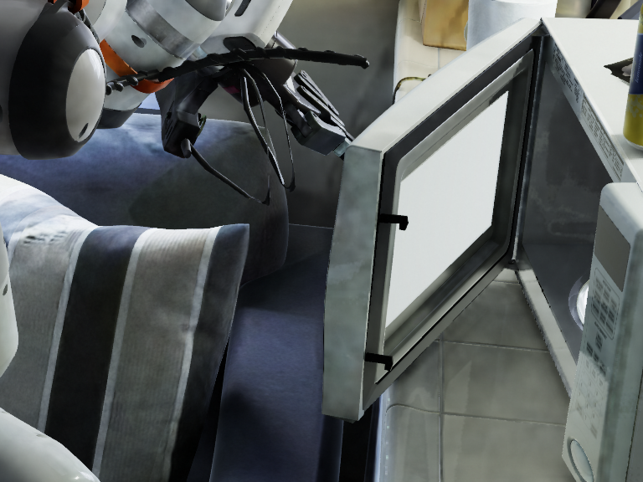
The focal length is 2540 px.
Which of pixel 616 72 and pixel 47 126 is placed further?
pixel 616 72

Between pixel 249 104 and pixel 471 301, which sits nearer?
pixel 249 104

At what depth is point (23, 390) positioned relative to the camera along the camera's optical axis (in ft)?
10.25

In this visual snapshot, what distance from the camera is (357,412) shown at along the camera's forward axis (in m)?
2.46

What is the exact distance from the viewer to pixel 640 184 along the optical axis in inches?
91.11

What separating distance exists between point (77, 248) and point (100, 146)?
313mm

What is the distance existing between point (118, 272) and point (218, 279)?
0.12m

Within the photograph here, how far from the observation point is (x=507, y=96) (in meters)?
2.68

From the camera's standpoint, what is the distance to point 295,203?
3.73 m

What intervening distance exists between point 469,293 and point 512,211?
0.12 meters

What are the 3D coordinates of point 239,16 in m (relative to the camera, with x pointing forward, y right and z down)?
(2.301, -0.074, -0.204)

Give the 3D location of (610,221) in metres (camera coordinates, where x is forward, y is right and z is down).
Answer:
(2.291, 0.261, -0.018)

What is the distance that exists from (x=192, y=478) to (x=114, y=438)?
0.27 m

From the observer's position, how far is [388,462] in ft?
7.98

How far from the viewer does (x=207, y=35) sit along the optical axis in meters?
2.24

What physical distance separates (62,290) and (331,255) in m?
0.79

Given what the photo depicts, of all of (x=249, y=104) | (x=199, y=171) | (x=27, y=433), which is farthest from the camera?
(x=199, y=171)

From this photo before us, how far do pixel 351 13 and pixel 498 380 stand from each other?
1.11 m

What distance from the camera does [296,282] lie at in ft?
11.36

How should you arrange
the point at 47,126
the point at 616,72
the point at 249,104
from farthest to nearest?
the point at 616,72 > the point at 249,104 > the point at 47,126

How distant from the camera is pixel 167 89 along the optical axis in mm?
2403

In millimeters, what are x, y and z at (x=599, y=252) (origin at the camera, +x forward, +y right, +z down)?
(2318, 254, 10)

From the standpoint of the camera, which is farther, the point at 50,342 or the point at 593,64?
the point at 50,342
